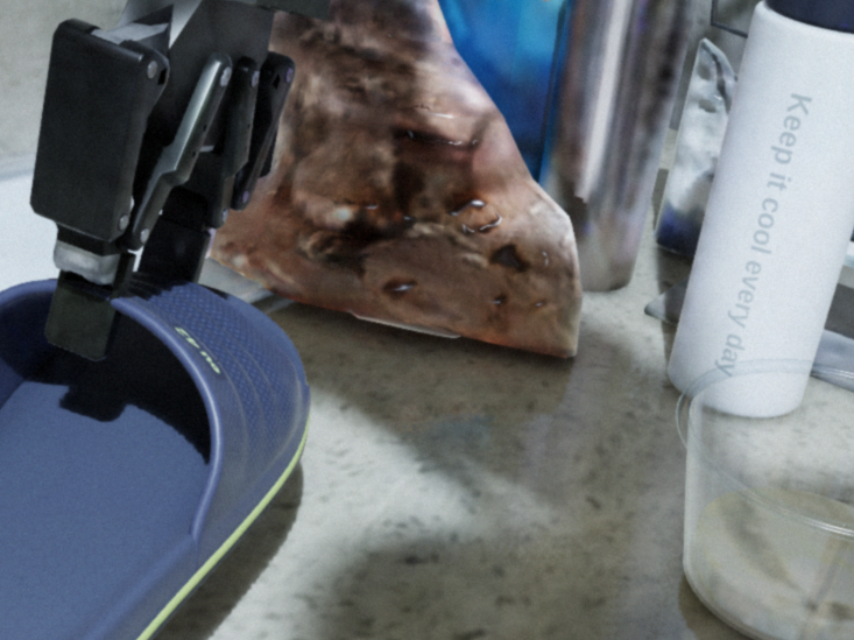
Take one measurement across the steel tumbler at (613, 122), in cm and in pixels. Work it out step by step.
Real size ≈ 6.8 cm
Edge pixels: (550, 111), (667, 132)
Size in the image = √((667 − 550)² + (132 − 111)²) = 119 px
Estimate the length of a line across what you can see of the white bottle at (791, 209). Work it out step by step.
Real size ≈ 7.0 cm
Edge pixels: (710, 190), (853, 225)
Size in the image = √((853 − 710)² + (225 − 190)²) = 147 px
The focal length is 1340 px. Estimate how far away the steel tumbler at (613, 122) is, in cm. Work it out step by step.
Depth = focal length × real size ÷ size in the image = 1340 × 6.8 ÷ 119 = 76.6 cm
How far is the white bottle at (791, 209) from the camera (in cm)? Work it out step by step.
Depth = focal length × real size ÷ size in the image = 1340 × 7.0 ÷ 147 = 63.8 cm
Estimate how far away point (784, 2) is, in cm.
59.9
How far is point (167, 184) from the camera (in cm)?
42.3
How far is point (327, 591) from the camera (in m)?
0.517
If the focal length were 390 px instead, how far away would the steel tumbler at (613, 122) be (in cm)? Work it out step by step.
Depth = focal length × real size ÷ size in the image = 390 × 6.8 ÷ 119 = 22.3 cm
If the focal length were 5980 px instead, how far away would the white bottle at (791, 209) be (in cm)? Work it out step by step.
Depth = focal length × real size ÷ size in the image = 5980 × 7.0 ÷ 147 = 284.8 cm
